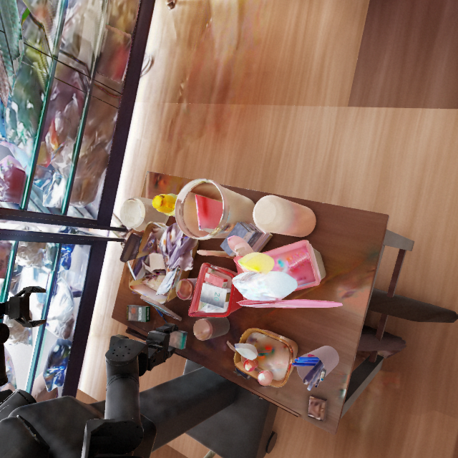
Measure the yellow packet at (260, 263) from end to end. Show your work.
Physical span ≈ 8.0 cm
Edges: (239, 259), (273, 266)
Apparent span = √((273 - 239)² + (266 - 259)²) = 35 px
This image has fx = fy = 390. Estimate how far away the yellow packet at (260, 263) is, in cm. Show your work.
Depth = focal length × physical span / apparent span = 390 × 8.0 / 35 = 89.1 cm
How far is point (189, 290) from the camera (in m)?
1.207
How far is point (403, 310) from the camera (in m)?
1.479
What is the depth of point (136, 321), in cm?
146.2
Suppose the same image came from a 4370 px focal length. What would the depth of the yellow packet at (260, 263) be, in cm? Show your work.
Depth = focal length × physical span / apparent span = 4370 × 8.0 / 35 = 998.9 cm
